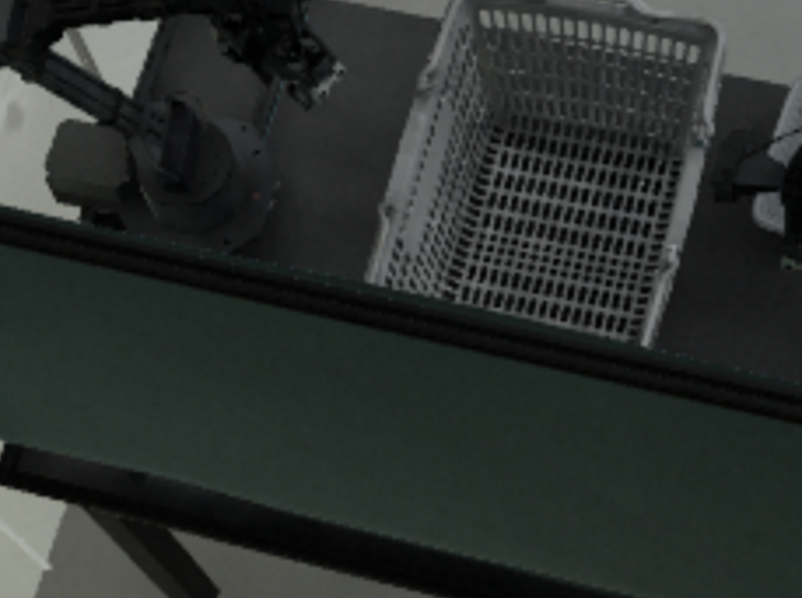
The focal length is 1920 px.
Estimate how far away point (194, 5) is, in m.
2.002
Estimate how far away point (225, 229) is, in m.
2.437
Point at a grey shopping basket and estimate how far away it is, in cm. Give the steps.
Location: (709, 36)
Endpoints: (410, 115), (696, 187)
Apparent size = √((696 - 410)² + (187 - 115)²) = 295 px
True size ≈ 34.1 cm
Distance from the camera = focal length × true size / apparent size = 1920 × 34.1 / 295 = 221.9 cm
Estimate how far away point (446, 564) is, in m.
2.299
